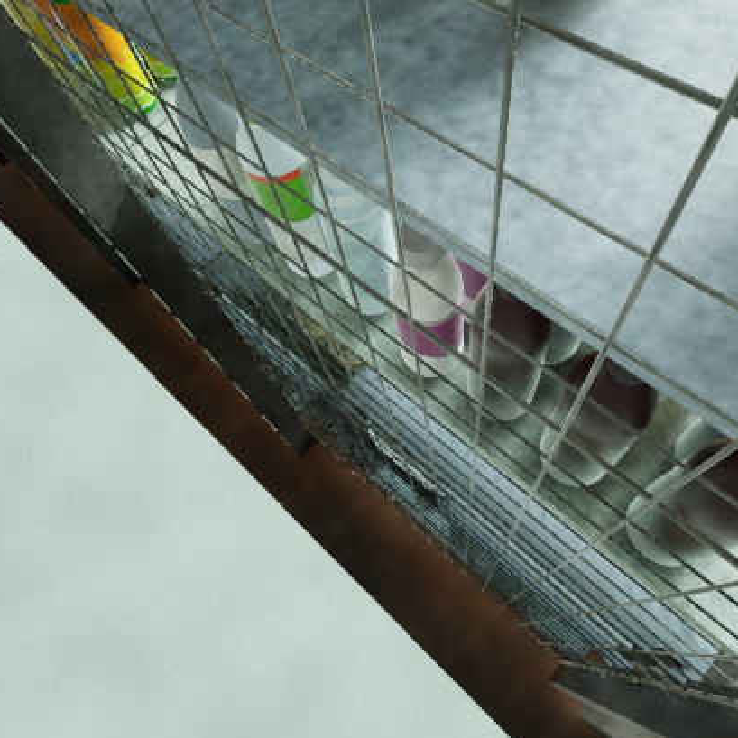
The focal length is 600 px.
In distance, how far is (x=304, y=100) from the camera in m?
0.34

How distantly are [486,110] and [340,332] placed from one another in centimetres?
33.5

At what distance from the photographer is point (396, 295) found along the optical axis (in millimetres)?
467

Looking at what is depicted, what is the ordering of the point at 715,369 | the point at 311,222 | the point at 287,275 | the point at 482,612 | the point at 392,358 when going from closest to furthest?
the point at 715,369 → the point at 311,222 → the point at 392,358 → the point at 287,275 → the point at 482,612

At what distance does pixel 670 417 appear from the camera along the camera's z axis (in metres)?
0.54

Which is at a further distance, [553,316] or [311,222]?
[311,222]

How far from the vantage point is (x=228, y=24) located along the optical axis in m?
0.38

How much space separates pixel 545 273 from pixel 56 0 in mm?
671

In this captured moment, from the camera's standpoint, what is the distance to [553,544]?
77.2 cm

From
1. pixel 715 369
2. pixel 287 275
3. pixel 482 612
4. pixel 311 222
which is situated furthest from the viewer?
pixel 482 612

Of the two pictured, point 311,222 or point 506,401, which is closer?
point 506,401

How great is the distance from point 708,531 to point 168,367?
6.030 feet

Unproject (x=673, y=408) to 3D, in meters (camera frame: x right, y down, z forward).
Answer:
(0.279, 0.035, 0.543)

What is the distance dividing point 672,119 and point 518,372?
0.668 feet

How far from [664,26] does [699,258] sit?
158mm

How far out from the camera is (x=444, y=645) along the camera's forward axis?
61.12 inches

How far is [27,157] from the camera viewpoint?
1.57 metres

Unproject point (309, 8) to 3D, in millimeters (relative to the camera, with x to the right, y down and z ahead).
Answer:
(-38, -232, 371)

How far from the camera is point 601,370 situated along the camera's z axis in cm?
36.1

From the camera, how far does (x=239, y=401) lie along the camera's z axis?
6.232ft

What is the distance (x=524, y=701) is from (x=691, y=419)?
120.9 cm

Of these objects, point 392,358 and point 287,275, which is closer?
point 392,358

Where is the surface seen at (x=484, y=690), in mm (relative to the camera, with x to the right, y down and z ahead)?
(282, 779, 1502)
